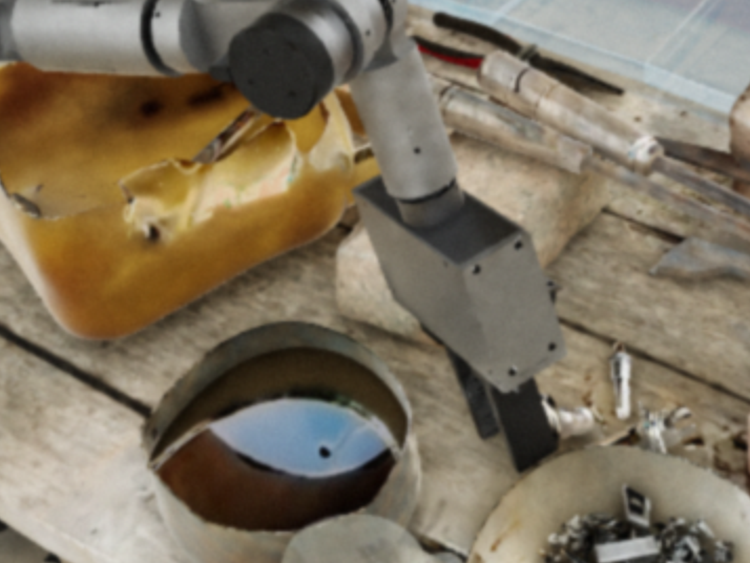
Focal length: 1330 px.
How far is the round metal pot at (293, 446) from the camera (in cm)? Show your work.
Actual span ≈ 16.2 cm
Opposite edges: (166, 525), (398, 383)
Apparent span = √((398 - 166)² + (525 - 383)²) = 272 px
Depth = focal length · actual span / apparent span = 1330 · 16.2 / 272 = 79.2 cm
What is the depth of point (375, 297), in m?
0.911
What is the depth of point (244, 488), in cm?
79.2
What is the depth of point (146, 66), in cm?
70.7
